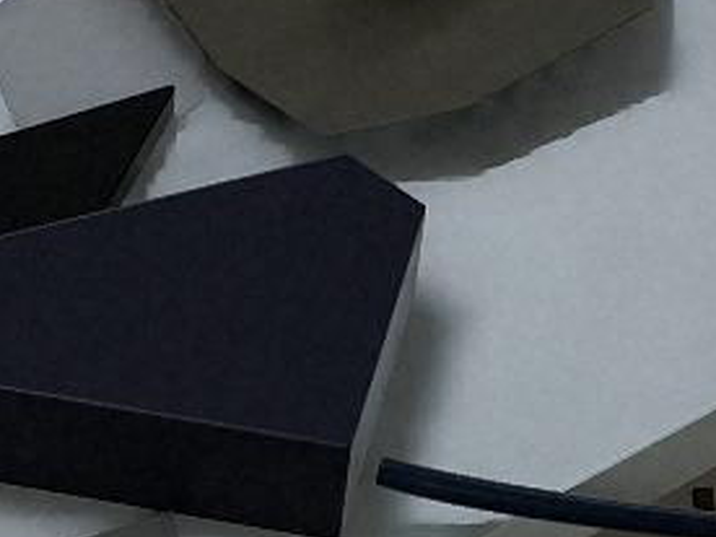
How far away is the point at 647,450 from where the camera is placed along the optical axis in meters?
0.933

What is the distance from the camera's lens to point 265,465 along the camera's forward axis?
2.881 ft

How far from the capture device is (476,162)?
3.349ft

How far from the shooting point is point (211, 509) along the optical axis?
35.05 inches

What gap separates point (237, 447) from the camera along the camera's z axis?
0.876 m

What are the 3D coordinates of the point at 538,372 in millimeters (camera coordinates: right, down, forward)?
(49, 28, 951)

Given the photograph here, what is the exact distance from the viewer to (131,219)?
3.060 ft

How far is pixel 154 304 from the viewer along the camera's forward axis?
2.973 ft

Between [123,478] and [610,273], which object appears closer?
[123,478]

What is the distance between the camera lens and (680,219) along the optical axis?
1.009 metres

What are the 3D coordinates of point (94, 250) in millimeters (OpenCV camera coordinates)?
(-69, -5, 921)

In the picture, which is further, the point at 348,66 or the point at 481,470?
the point at 348,66

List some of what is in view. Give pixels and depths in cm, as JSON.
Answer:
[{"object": "power brick", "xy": [234, 400], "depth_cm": 88.0}]

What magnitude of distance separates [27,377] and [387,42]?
196mm

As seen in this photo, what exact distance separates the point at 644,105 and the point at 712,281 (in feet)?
0.270

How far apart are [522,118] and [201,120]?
0.096 m

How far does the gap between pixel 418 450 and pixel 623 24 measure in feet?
0.588
